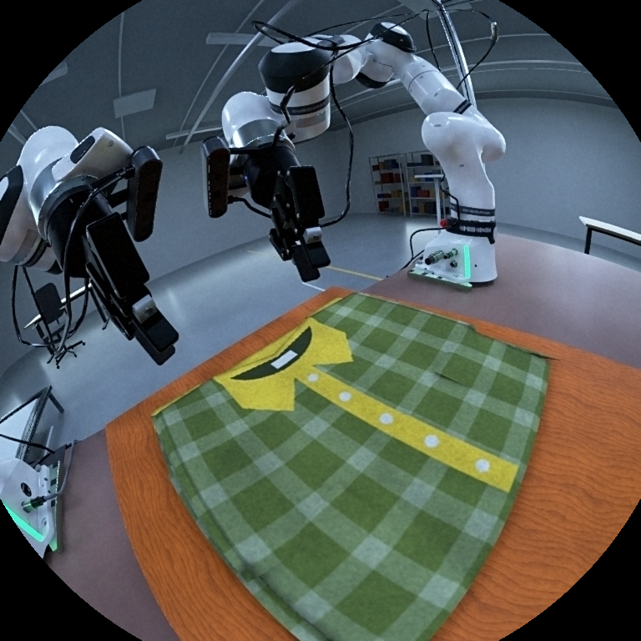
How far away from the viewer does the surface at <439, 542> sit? About 7.7 cm
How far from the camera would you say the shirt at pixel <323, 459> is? About 13.4 cm
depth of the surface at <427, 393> About 16.2 cm
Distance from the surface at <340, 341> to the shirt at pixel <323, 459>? About 11.9 cm
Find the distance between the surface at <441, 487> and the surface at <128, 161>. About 37.2 cm
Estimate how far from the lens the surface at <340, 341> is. About 23.4 cm
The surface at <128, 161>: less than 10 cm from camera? No
